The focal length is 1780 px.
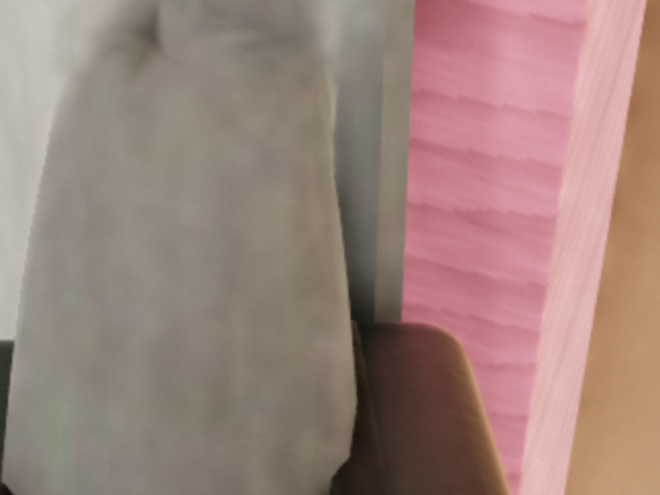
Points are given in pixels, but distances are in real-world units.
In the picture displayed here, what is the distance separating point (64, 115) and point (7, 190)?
1.7cm

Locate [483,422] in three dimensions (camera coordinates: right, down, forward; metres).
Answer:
(0.006, 0.006, 0.065)

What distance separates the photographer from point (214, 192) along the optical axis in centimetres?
6.0

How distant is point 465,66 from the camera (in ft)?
0.368

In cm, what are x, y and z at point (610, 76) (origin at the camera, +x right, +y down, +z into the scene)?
(1.9, -1.2, 12.1)

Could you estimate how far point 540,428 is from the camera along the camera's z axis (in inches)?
5.39

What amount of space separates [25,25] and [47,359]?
19 mm

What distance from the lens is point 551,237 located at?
0.389 ft

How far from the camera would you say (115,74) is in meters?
0.065

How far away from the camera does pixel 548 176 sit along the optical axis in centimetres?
11.5

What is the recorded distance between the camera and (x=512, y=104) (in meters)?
0.113

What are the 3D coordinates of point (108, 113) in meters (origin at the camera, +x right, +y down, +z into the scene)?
(-0.008, -0.005, 0.063)

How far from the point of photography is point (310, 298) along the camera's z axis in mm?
60

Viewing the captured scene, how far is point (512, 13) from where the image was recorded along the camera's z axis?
0.356 feet

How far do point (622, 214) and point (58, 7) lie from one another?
165 millimetres

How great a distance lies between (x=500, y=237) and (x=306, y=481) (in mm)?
63

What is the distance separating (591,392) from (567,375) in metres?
0.107
